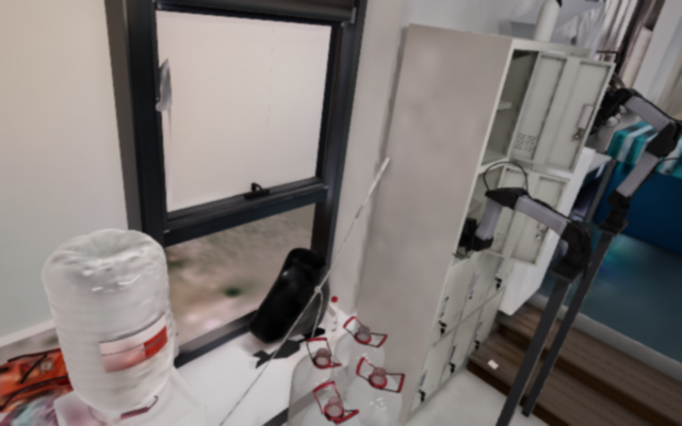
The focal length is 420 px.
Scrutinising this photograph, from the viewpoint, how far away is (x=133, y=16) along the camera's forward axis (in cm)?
115.2

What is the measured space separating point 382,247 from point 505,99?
0.836 metres

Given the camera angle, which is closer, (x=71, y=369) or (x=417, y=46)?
(x=71, y=369)

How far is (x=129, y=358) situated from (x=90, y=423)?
0.948 feet

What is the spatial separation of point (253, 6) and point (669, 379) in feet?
9.663

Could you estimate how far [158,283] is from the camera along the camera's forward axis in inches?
38.50

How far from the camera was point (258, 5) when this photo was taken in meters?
1.411

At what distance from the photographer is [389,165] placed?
1865 mm

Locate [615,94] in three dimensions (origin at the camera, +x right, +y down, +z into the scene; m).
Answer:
(1.118, -0.484, 1.730)

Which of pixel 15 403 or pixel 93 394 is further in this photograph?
pixel 15 403

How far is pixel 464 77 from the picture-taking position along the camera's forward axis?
153.6cm

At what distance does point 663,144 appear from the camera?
161.4cm

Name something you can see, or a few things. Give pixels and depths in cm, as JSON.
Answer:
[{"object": "grey locker door", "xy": [570, 89], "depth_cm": 160.0}, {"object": "upturned water jug", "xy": [82, 284], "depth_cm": 87.5}]

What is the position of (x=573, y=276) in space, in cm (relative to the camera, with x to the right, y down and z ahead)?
(75.7, 20.6, 138.1)

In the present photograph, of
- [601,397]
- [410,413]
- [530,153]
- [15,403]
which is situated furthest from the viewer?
[601,397]

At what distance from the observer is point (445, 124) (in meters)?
1.629

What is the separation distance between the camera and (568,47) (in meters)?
1.782

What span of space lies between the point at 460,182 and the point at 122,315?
48.52 inches
